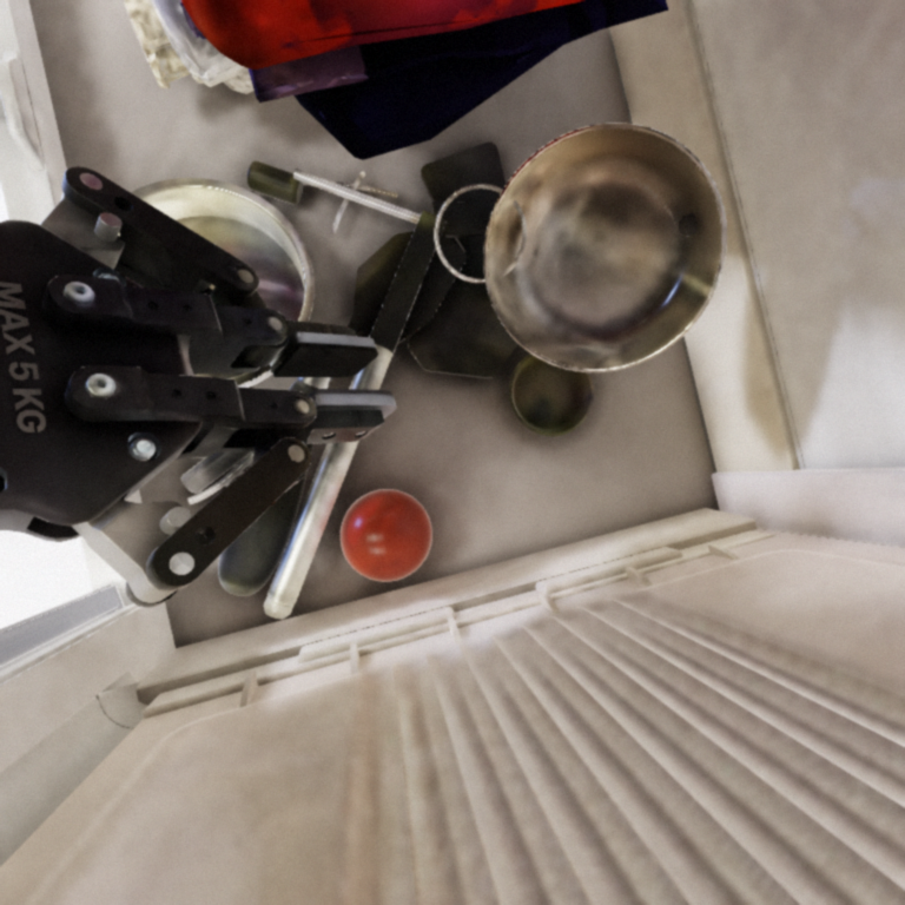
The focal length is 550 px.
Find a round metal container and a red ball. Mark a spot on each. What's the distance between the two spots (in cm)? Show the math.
Round metal container: pixel (625, 289), depth: about 22.1 cm
Red ball: pixel (391, 542), depth: about 22.2 cm
Offset across the image: about 13.8 cm
Depth offset = 22.2 - 22.1 = 0.1 cm
Distance = sqrt(offset across the image^2 + depth offset^2) = sqrt(13.8^2 + 0.1^2) = 13.8 cm
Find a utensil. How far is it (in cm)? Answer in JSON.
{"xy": [285, 183], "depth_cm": 24.6}
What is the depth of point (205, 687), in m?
0.20
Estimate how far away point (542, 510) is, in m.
0.27
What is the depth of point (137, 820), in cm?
12.3
